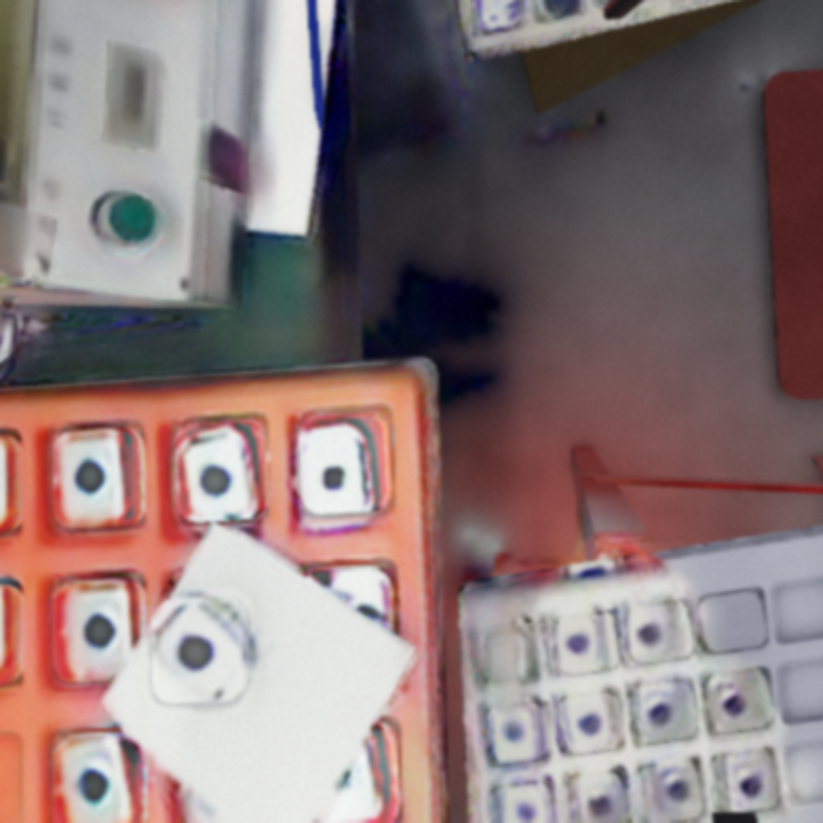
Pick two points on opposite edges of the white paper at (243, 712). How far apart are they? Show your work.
Real size: about 14.1 cm
Edges: (181, 813), (320, 587)
Size in pixels = sqrt((320 - 181)^2 + (813 - 587)^2) = 265 px
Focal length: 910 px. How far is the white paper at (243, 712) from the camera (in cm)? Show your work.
Distance from the camera = focal length * real size / size in pixels = 910 * 14.1 / 265 = 48.4 cm
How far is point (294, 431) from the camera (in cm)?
50.0
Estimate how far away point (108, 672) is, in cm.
49.3
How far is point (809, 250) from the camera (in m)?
1.281
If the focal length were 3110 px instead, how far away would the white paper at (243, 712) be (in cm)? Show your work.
Distance from the camera = focal length * real size / size in pixels = 3110 * 14.1 / 265 = 165.5 cm
